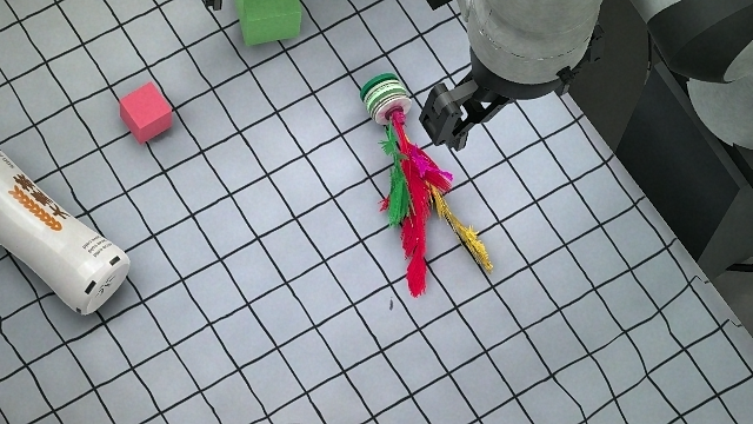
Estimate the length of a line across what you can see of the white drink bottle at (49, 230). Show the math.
Real size ≈ 5.6 cm
Opposite edges: (24, 262), (65, 211)
Size in pixels = √((65 − 24)² + (262 − 211)²) = 65 px
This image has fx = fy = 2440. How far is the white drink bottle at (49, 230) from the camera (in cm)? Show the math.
Distance = focal length × real size ÷ size in pixels = 2440 × 5.6 ÷ 65 = 210.2 cm
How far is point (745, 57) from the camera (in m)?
1.59
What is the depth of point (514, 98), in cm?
174.8
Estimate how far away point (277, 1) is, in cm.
216.2
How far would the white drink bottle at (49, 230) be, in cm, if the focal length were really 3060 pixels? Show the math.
Distance = focal length × real size ÷ size in pixels = 3060 × 5.6 ÷ 65 = 263.6 cm
